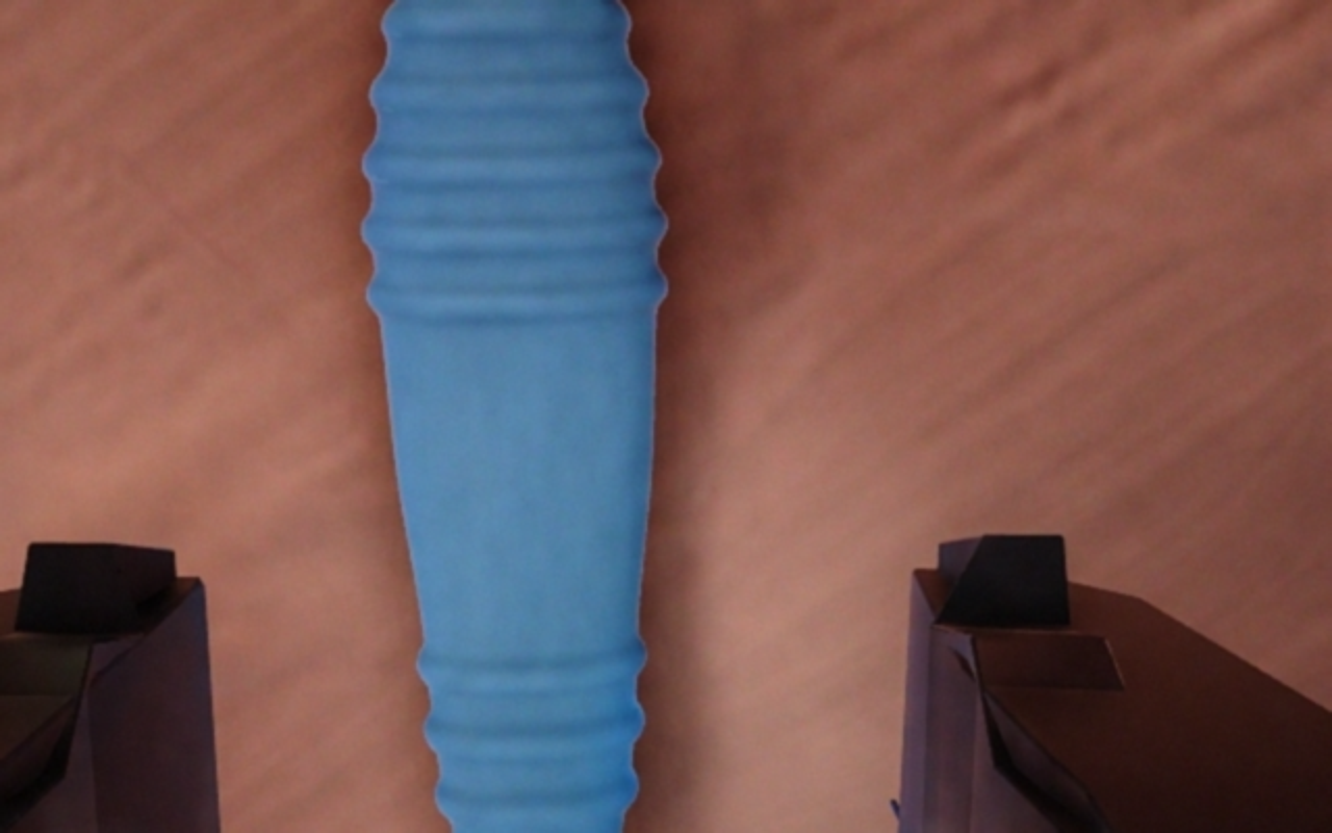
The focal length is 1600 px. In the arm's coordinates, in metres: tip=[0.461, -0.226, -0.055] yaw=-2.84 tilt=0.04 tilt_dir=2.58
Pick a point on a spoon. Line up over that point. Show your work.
Spoon: at (523, 390)
Where the gripper would land: (585, 542)
Offset right in the image: about -0.004 m
Offset up in the image: about 0.013 m
Image right, in the arm's axes = (cos(yaw), sin(yaw)) = (cos(-2.84), sin(-2.84)) = (-0.955, -0.297)
Image up, in the arm's axes = (-sin(yaw), cos(yaw)) = (0.297, -0.955)
Move = offset right * image right + offset up * image up = -0.004 * (-0.955, -0.297) + 0.013 * (0.297, -0.955) = (0.008, -0.011) m
New position = tip + move = (0.461, -0.226) + (0.008, -0.011) = (0.469, -0.237) m
Length of the move = sqrt(0.008^2 + (-0.011)^2) = 0.014 m
Lined up before the move (within 0.02 m)? 0.014 < 0.02, so yes
